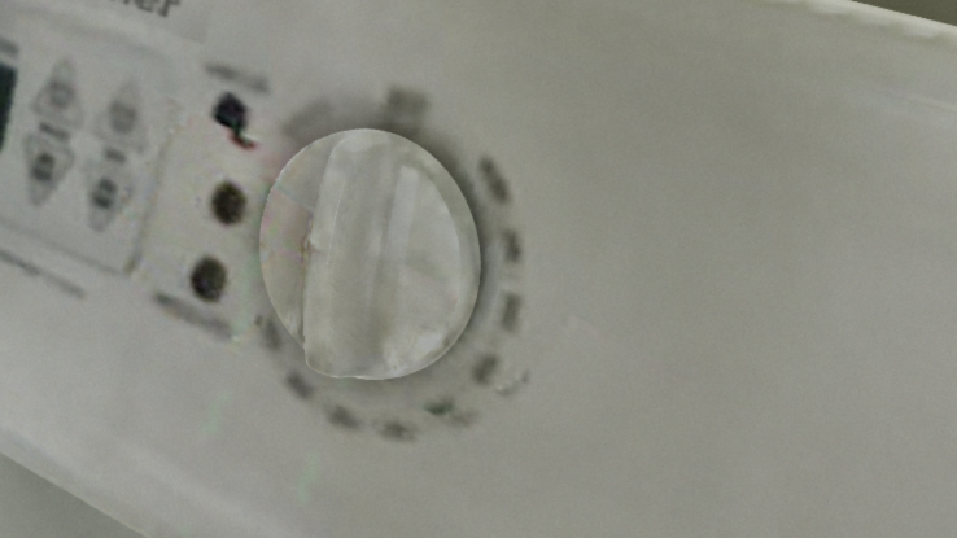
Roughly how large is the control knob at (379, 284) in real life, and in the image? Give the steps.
Real span ≈ 5.0 cm
Edge pixels: (330, 135), (409, 373)
Apparent span = √((409 - 330)² + (373 - 135)²) = 251 px
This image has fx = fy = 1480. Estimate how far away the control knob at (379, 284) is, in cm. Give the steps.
Depth = focal length × real span / apparent span = 1480 × 5.0 / 251 = 29.5 cm
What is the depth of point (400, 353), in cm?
29.4
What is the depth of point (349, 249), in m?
0.288
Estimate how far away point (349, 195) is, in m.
0.285
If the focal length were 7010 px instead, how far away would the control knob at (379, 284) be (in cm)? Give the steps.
Depth = focal length × real span / apparent span = 7010 × 5.0 / 251 = 139.6 cm
